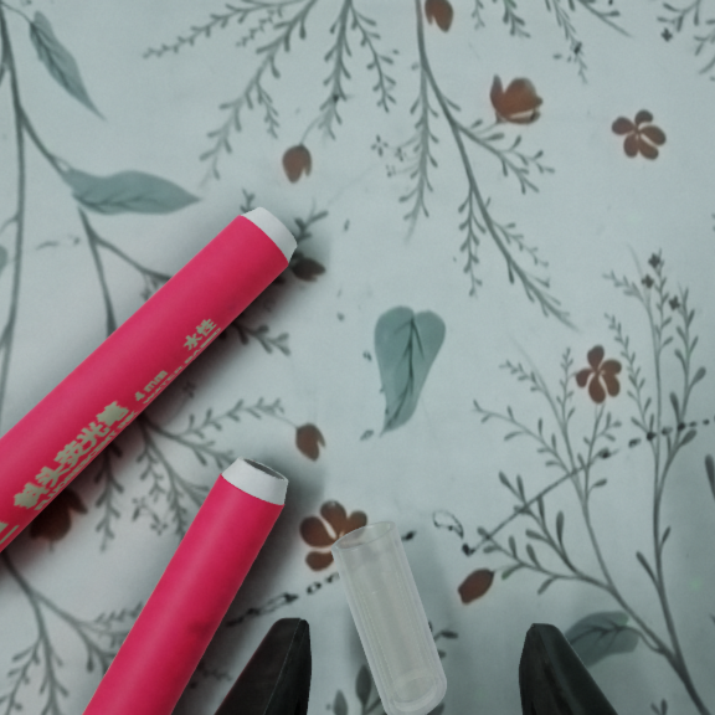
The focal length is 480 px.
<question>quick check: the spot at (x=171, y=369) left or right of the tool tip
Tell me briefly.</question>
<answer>I'm going with left.</answer>
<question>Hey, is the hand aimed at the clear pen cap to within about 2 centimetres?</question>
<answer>yes</answer>
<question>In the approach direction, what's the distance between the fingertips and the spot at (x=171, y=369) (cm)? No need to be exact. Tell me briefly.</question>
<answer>Still 3 centimetres.</answer>
